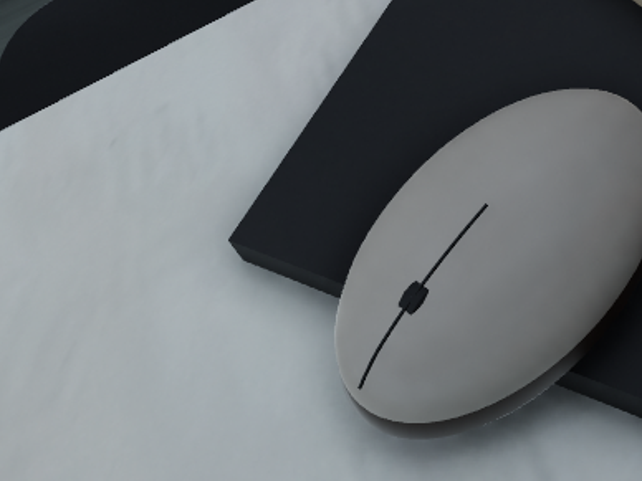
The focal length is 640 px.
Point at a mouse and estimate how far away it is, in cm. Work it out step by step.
Position in the image: (533, 232)
Edge pixels: (412, 176), (587, 351)
Span in pixels = √((587 − 412)² + (351 − 176)²) = 247 px
Real span ≈ 6.1 cm
Distance from the camera = focal length × real span ÷ span in pixels = 640 × 6.1 ÷ 247 = 15.8 cm
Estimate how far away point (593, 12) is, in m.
0.230
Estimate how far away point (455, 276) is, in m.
0.148
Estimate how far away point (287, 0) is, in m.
0.304
